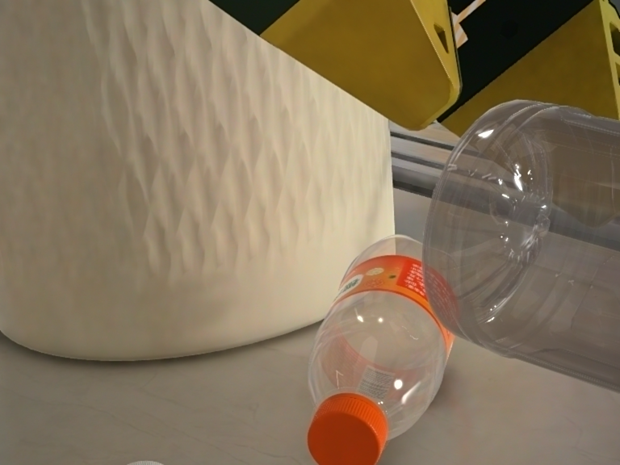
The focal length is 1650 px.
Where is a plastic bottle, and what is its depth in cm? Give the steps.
Position in the image: (387, 358)
Endpoints: (327, 313), (445, 365)
Size in pixels = sqrt((445 - 327)^2 + (365 - 313)^2) = 129 px
True size ≈ 5.4 cm
Distance = focal length * true size / size in pixels = 1650 * 5.4 / 129 = 69.1 cm
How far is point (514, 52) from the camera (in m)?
0.463
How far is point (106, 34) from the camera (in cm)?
73.5
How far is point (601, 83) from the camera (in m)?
0.445
